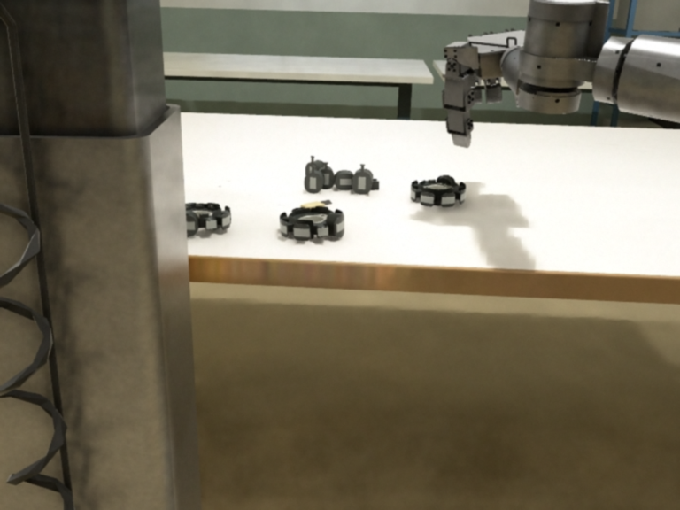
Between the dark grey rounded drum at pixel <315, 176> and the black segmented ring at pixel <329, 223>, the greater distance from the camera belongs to the dark grey rounded drum.
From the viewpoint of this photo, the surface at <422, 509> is 162cm away.
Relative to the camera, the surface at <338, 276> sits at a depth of 82cm.
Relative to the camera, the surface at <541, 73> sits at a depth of 69cm.
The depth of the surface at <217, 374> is 217cm.
